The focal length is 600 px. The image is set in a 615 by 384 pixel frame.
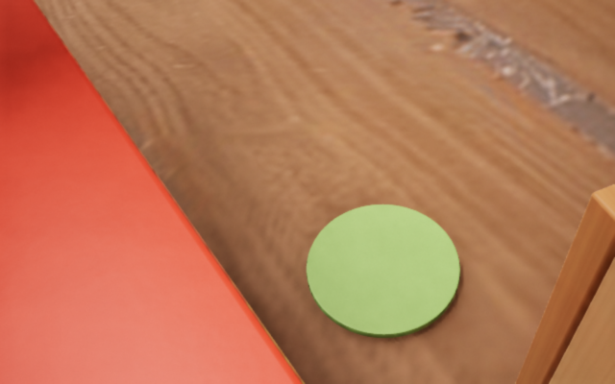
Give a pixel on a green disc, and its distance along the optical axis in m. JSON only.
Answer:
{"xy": [367, 252], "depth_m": 0.173}

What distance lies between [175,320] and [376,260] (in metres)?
0.100

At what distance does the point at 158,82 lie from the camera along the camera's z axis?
0.785 ft

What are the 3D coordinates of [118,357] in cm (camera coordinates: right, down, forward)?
(-2.4, 2.1, 7.6)

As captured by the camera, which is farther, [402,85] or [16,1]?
[402,85]

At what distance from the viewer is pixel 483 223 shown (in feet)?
0.587

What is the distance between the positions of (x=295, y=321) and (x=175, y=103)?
10.6cm

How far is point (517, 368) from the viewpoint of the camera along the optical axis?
0.493 ft

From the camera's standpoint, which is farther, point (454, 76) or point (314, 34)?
point (314, 34)

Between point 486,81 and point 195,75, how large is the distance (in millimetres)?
113

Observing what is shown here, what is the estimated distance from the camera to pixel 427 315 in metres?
0.159

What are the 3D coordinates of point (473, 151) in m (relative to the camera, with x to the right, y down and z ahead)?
(0.055, -0.014, 0.197)

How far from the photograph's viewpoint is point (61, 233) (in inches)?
3.54

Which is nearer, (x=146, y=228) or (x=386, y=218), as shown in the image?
(x=146, y=228)

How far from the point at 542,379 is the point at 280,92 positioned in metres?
0.147

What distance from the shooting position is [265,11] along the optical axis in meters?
0.262

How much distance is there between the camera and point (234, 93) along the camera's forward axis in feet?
0.753

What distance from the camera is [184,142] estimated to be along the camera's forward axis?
21.6cm
